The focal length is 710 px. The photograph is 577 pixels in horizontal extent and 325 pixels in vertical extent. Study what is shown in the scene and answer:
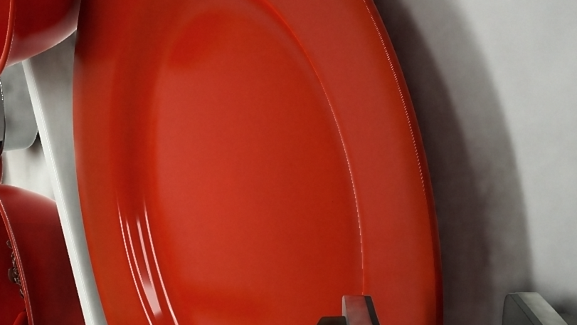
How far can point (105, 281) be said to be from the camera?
0.368 metres

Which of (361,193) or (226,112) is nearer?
(361,193)

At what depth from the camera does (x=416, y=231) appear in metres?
0.171

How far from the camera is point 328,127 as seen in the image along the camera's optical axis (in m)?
0.223

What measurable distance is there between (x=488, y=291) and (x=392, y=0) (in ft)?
0.273

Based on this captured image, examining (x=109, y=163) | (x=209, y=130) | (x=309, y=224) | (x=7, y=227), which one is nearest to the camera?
(x=309, y=224)

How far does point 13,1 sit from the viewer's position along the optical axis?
0.303 m

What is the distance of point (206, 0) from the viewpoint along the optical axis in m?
0.273

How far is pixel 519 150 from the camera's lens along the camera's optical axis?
17.0cm

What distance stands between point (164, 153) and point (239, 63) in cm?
8.2

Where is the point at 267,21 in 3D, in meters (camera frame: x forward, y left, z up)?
(0.243, 0.007, 0.048)

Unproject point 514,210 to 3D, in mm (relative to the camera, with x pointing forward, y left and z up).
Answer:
(173, -55, -12)

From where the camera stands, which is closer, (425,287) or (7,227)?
(425,287)

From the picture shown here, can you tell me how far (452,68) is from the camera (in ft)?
0.604

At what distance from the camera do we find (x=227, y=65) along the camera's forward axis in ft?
0.883

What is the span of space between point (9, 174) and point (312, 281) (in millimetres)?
460

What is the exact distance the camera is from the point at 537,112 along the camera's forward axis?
6.47 inches

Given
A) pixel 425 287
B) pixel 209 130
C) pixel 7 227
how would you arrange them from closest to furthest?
1. pixel 425 287
2. pixel 209 130
3. pixel 7 227

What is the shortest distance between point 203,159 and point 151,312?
9.3 centimetres

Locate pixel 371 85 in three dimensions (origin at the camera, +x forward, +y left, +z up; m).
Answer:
(0.179, -0.021, 0.019)

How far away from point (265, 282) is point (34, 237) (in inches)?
8.02

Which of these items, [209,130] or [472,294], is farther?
[209,130]

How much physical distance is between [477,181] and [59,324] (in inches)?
12.09
